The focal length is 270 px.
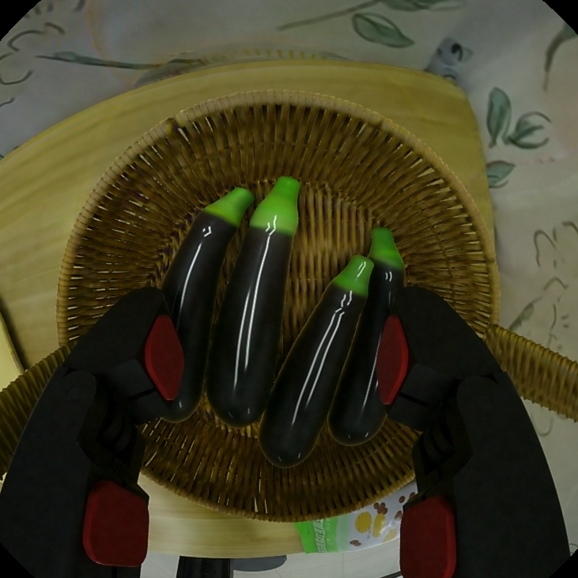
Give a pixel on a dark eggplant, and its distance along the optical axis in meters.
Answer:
[247, 345], 0.142 meters

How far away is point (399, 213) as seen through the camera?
0.158m

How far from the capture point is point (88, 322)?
0.393 feet

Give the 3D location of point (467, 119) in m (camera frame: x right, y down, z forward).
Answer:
(0.176, -0.169, 0.182)

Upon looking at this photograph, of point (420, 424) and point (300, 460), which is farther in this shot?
point (300, 460)

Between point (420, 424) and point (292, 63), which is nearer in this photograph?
point (420, 424)

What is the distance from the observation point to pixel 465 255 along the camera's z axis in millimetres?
134

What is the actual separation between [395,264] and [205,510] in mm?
340

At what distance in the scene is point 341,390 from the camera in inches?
6.68

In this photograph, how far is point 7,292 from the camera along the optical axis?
0.541 feet

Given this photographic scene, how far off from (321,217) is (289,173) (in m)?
0.037

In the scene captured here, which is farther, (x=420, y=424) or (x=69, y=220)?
(x=69, y=220)

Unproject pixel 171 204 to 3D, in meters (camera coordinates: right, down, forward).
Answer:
(-0.072, -0.052, 0.146)

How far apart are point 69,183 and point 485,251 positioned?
305 mm

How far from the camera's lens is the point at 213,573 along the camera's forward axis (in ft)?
1.212

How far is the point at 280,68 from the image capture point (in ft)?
0.530

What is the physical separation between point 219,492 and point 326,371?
120 mm

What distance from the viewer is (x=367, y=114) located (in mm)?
95
